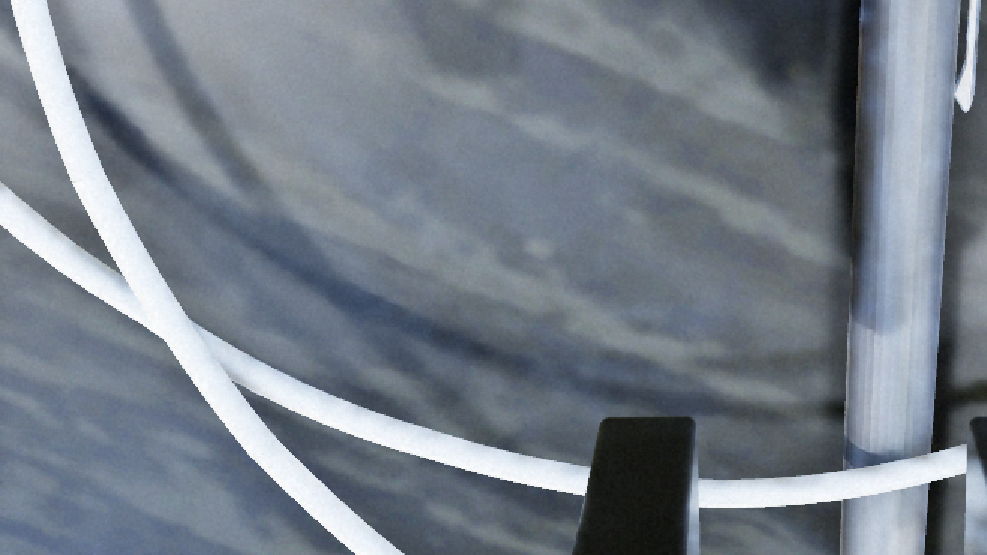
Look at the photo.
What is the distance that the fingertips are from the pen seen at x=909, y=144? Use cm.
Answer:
4
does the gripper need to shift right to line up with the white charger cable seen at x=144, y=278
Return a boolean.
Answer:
False
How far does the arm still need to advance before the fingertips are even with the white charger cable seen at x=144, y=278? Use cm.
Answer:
3
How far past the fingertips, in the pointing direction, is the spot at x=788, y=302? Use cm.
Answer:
5
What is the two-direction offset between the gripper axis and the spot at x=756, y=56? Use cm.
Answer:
1 left and 3 up
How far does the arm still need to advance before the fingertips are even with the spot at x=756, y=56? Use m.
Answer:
0.04
